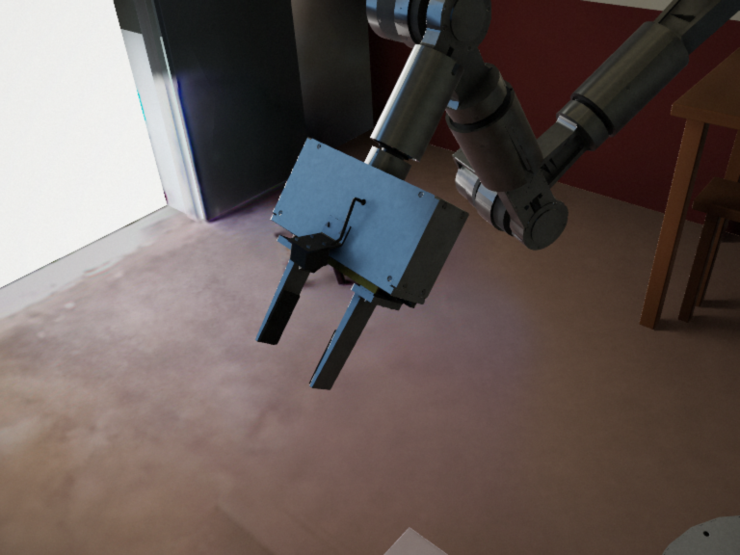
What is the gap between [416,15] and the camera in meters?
0.554

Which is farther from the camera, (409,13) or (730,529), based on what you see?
(730,529)

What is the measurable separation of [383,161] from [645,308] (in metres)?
1.882

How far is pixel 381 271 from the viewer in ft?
1.728

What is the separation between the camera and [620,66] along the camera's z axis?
795 millimetres

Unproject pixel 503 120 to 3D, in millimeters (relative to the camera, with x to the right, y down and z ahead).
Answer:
(126, -148, 639)

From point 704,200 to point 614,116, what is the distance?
54.56 inches

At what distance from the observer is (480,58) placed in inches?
24.64

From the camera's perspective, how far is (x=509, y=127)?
0.647m

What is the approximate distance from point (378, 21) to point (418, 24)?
0.056m

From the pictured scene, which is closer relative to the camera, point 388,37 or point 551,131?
point 388,37

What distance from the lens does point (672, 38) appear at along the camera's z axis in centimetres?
78.5

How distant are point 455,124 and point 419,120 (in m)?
0.130

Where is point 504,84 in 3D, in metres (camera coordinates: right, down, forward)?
(0.128, -0.183, 0.642)

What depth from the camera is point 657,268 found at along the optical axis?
2.102 metres

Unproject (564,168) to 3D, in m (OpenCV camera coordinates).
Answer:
(0.239, -0.135, 0.833)

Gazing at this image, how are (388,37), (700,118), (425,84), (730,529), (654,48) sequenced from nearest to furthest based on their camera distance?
1. (425,84)
2. (388,37)
3. (654,48)
4. (730,529)
5. (700,118)

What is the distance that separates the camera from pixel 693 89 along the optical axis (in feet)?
6.181

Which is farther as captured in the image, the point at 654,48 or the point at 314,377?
the point at 654,48

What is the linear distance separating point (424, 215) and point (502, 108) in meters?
0.196

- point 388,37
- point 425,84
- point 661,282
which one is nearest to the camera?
point 425,84

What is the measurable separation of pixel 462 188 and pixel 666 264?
144.6cm

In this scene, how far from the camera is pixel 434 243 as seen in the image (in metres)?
0.523
